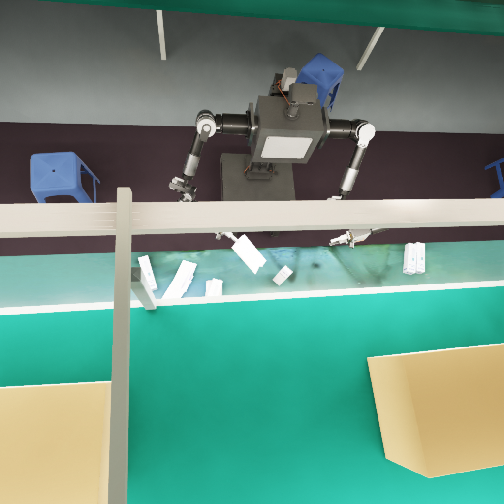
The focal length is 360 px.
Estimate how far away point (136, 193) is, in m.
2.757
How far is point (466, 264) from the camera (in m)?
2.151
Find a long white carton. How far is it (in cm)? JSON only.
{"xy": [412, 254], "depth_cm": 206.4}
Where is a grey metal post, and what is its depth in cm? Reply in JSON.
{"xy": [145, 296], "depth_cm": 113.0}
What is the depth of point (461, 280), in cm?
211.2
